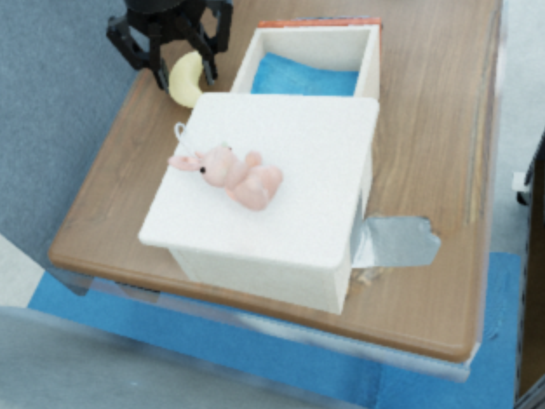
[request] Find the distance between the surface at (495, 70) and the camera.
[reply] 52.5 cm
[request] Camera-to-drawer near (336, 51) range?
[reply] 48.6 cm
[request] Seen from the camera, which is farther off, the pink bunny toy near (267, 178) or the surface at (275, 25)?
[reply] the surface at (275, 25)
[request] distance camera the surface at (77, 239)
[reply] 49.3 cm
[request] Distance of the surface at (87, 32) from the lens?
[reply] 53.1 cm
